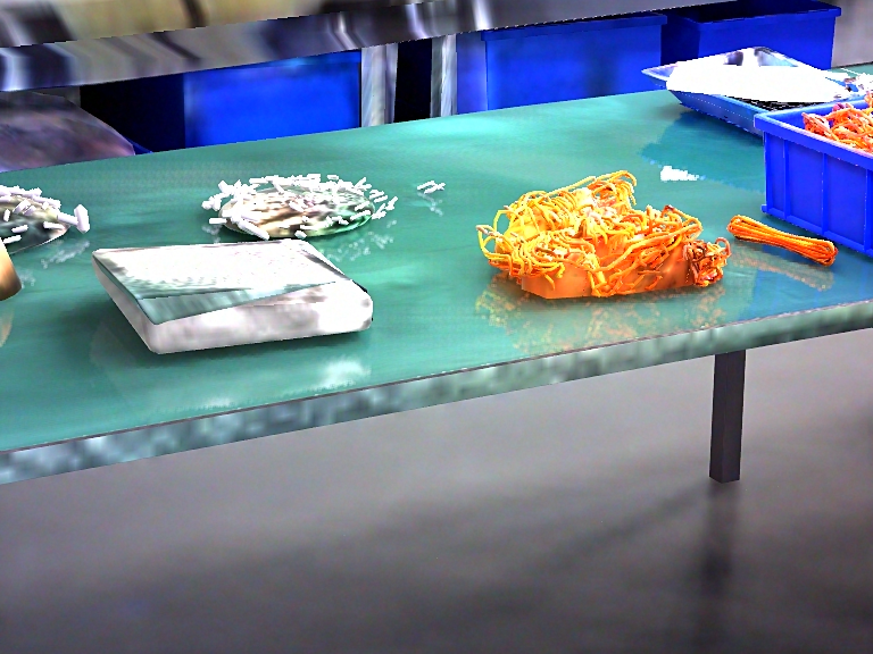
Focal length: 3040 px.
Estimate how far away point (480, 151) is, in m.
4.774
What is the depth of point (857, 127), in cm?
430.9
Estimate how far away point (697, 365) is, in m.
5.984
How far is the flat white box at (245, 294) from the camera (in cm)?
386.4
